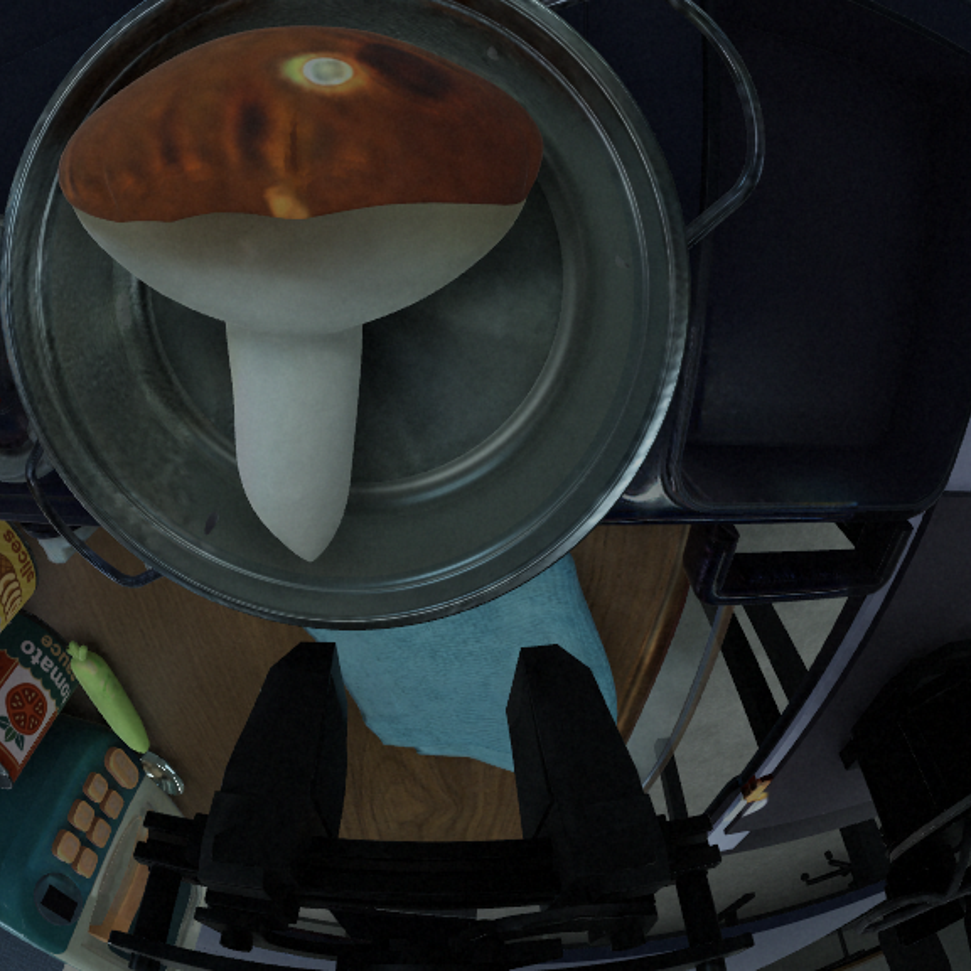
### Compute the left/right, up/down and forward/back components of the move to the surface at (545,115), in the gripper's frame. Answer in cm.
1.8cm right, 10.6cm up, 1.3cm forward

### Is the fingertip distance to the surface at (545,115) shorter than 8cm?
nope

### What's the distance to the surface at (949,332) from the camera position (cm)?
10.2cm

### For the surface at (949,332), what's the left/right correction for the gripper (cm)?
15.2cm right

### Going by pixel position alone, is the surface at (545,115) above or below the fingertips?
above

